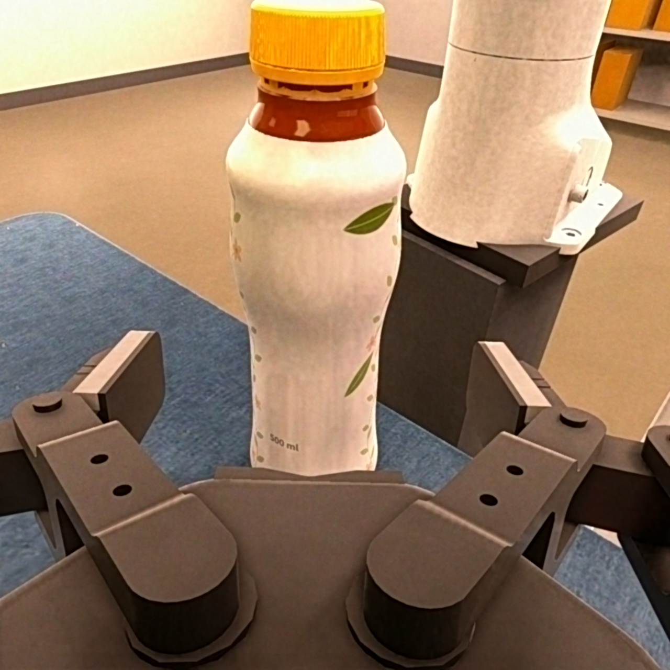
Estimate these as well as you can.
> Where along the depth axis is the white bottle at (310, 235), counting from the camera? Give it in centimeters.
It's 16.0 centimeters away.
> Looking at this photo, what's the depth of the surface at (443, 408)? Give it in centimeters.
Estimated at 54.3 centimeters.
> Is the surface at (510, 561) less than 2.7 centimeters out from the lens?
No.
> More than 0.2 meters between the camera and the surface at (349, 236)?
No.
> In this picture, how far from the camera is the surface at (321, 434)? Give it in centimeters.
21.7 centimeters, roughly.
